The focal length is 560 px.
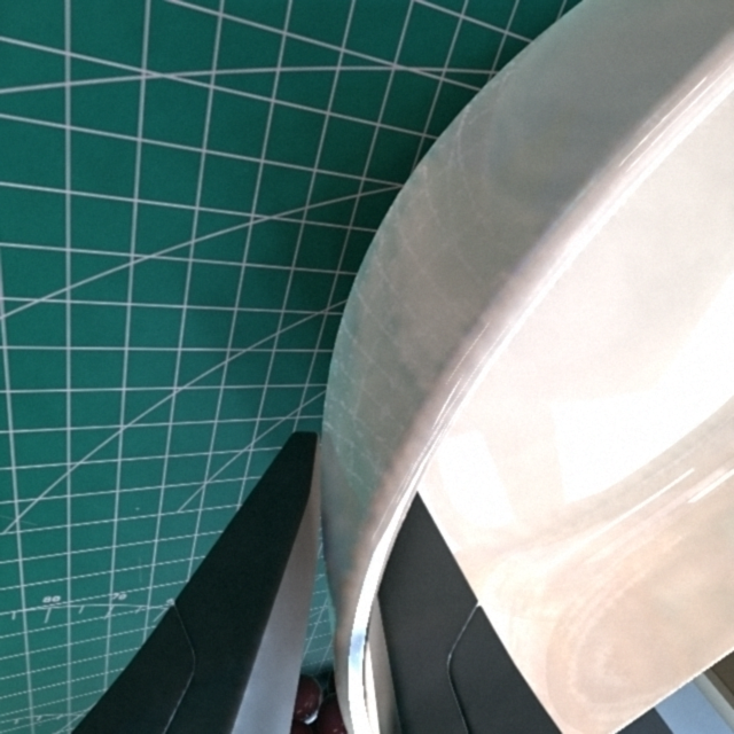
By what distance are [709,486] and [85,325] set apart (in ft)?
0.750

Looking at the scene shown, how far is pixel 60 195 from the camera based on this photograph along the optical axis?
89 mm

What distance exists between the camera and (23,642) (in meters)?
0.149

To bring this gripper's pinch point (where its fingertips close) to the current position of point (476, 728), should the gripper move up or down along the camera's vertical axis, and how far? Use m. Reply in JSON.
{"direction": "down", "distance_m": 0.017}

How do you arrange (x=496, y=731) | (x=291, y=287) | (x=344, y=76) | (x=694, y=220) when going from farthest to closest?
(x=694, y=220)
(x=291, y=287)
(x=344, y=76)
(x=496, y=731)

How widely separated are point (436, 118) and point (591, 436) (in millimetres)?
117

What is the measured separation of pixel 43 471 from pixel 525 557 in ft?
0.519

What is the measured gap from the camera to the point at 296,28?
0.088m

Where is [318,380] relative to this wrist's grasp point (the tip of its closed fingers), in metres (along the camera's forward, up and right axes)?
(0.041, 0.011, -0.006)

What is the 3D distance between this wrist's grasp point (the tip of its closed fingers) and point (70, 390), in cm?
5.6

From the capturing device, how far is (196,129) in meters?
0.091

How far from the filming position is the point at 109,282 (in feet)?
0.330

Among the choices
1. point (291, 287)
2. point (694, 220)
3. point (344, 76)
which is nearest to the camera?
point (344, 76)

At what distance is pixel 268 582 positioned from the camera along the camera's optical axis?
0.205 feet

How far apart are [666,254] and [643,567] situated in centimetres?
13.1

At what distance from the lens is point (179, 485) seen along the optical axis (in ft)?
0.450

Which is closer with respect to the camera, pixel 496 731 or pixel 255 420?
pixel 496 731

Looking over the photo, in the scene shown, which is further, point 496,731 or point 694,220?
point 694,220

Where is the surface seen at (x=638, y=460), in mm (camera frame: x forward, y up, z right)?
(208, -35, 100)

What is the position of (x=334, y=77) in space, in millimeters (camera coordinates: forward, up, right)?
(95, 49, -6)

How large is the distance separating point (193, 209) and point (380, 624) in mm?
74

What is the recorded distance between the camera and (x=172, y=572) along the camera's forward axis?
0.511ft

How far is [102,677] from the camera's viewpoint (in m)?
0.173

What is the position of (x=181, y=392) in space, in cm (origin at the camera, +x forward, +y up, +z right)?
(12.1, -0.6, -4.0)

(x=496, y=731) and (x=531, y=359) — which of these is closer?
(x=496, y=731)

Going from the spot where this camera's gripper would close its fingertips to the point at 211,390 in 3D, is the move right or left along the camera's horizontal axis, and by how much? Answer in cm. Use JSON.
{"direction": "left", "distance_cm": 2.9}

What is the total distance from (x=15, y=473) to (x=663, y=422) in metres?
0.195
